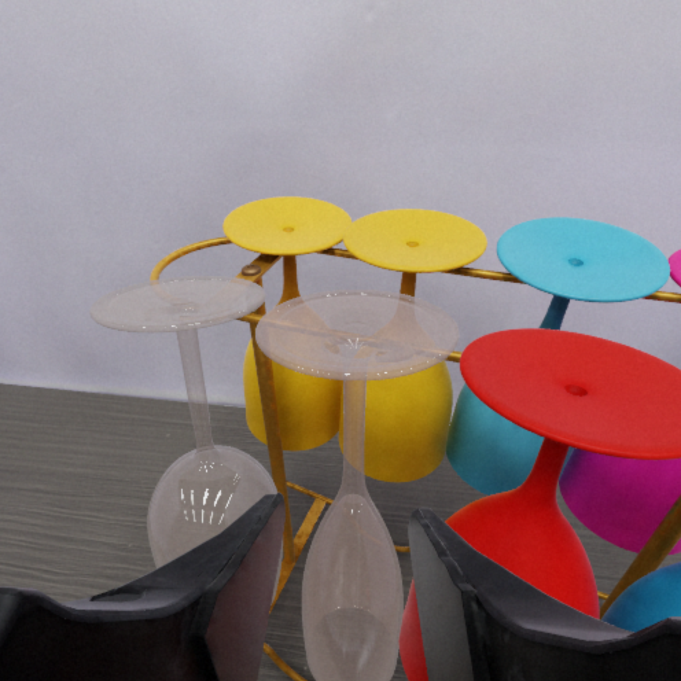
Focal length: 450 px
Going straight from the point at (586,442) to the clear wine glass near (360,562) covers 0.117 m.
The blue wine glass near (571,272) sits 0.221 m from the camera.
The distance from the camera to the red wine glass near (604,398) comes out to 0.146 m.
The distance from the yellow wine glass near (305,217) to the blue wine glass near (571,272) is 0.150 m.
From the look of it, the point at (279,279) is 0.570 m from the camera.
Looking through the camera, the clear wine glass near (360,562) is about 0.192 m away.
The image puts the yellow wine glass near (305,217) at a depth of 0.279 m.
